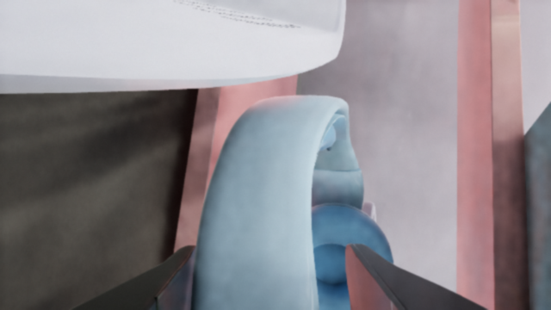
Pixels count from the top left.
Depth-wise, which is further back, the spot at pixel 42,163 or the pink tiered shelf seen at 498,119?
pink tiered shelf seen at 498,119

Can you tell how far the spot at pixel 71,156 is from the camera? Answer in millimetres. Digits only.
200

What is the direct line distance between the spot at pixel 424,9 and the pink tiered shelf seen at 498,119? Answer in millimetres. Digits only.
351

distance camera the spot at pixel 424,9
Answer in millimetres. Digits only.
552

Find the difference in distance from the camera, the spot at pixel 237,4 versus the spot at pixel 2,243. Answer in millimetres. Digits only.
66

